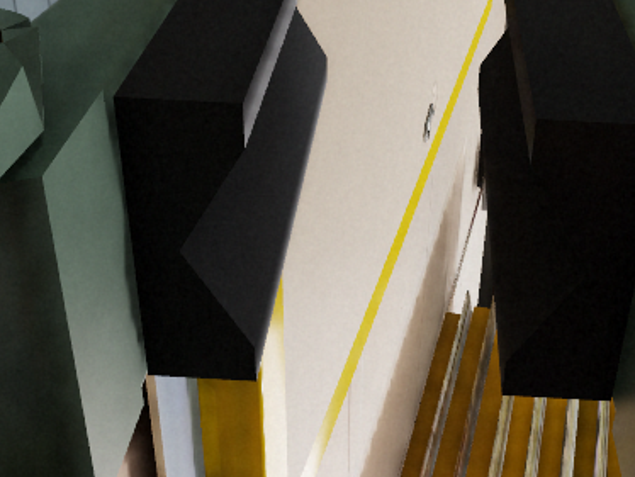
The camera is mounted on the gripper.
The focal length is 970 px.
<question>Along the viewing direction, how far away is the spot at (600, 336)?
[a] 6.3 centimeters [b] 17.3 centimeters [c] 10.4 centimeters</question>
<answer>a</answer>
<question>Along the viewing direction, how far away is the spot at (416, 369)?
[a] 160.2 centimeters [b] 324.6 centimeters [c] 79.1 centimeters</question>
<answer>c</answer>
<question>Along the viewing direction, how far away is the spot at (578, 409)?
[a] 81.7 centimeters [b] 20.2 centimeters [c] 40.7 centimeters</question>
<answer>a</answer>
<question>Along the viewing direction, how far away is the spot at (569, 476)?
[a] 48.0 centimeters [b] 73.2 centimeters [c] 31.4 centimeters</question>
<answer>b</answer>
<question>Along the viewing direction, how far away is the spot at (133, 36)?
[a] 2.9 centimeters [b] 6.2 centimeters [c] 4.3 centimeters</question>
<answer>b</answer>
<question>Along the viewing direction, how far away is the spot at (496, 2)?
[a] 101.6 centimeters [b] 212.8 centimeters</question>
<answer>a</answer>
